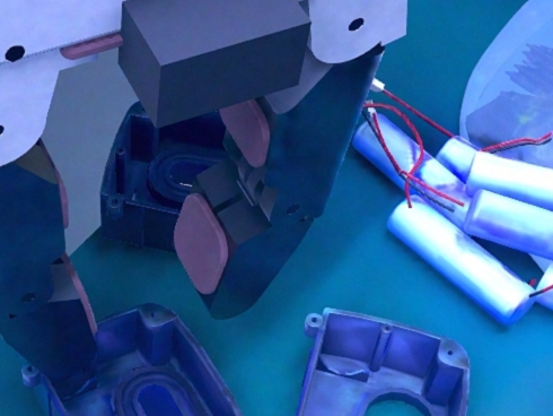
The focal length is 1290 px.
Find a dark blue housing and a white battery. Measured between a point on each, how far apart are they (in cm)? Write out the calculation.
Dark blue housing: pixel (82, 409), depth: about 49.8 cm
White battery: pixel (463, 269), depth: about 52.4 cm
Difference across the image: about 16.3 cm
Depth difference = 52.4 - 49.8 = 2.6 cm
Straight-line distance = sqrt(difference across the image^2 + depth difference^2) = sqrt(16.3^2 + 2.6^2) = 16.5 cm
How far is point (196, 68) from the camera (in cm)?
30.8
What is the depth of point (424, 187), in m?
0.529
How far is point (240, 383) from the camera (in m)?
0.509
